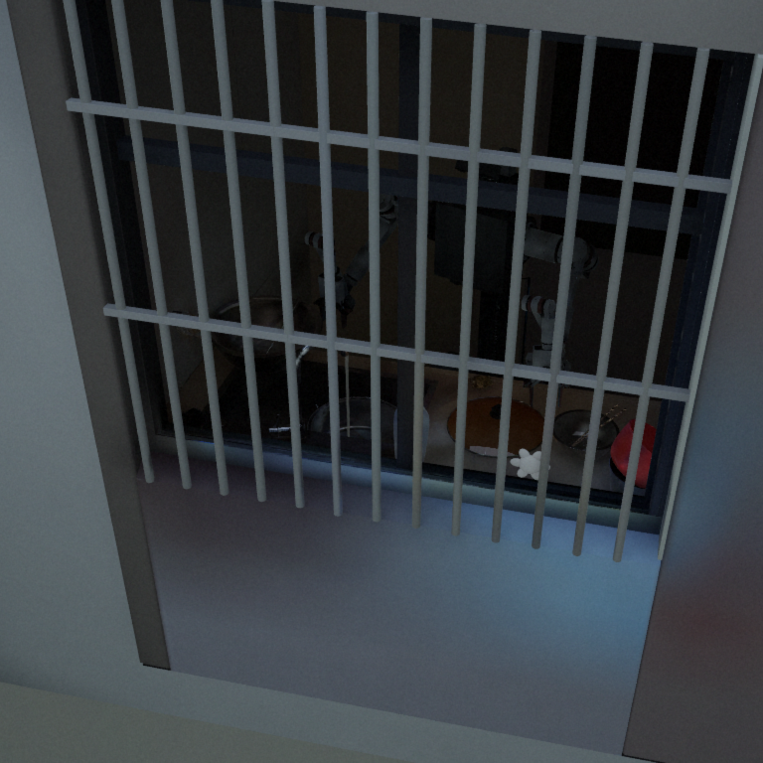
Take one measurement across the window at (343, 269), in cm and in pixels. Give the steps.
Real size ≈ 147.8 cm
Edge pixels: (105, 243), (713, 310)
Apparent size = sqrt((713 - 105)^2 + (310 - 243)^2) = 612 px
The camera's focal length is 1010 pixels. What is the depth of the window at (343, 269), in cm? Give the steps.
Distance = focal length * real size / apparent size = 1010 * 147.8 / 612 = 243.9 cm
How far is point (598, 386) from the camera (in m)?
2.370
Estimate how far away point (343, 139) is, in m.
2.148
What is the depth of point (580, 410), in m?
3.143
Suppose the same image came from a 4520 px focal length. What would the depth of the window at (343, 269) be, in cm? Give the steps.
Distance = focal length * real size / apparent size = 4520 * 147.8 / 612 = 1091.6 cm
